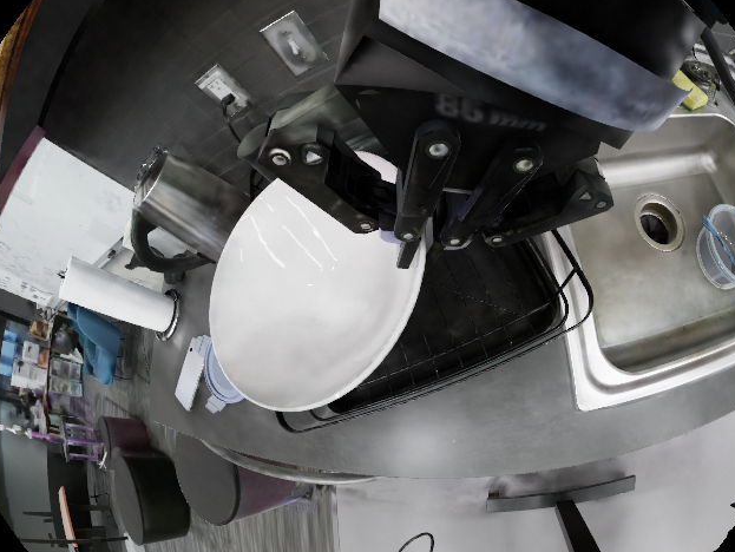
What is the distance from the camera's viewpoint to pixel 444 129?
0.216ft

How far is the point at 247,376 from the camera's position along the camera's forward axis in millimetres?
188

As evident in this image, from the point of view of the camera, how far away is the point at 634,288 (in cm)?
35.6

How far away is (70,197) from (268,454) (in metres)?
1.316

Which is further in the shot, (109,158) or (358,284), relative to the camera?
(109,158)

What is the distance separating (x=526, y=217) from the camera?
0.358ft

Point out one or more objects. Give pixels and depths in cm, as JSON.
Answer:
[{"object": "black dish rack", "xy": [505, 294], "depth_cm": 32.1}, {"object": "paper towel roll", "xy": [89, 284], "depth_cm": 42.9}, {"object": "steel kettle", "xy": [168, 201], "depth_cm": 40.7}]

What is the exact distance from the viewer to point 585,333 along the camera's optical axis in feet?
0.902

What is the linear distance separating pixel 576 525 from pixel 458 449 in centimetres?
74.2

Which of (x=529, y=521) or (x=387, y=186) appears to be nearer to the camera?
(x=387, y=186)

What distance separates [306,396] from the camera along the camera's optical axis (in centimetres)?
16.1

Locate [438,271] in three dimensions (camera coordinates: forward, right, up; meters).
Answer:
(0.370, 0.088, 0.005)

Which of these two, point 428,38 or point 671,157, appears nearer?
point 428,38

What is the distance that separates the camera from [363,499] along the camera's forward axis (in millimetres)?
1082

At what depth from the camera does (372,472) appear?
329mm

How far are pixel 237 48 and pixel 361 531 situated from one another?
167.2 centimetres

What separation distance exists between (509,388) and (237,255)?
310 mm

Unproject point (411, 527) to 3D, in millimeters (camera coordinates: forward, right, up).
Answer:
(952, 179, -1056)
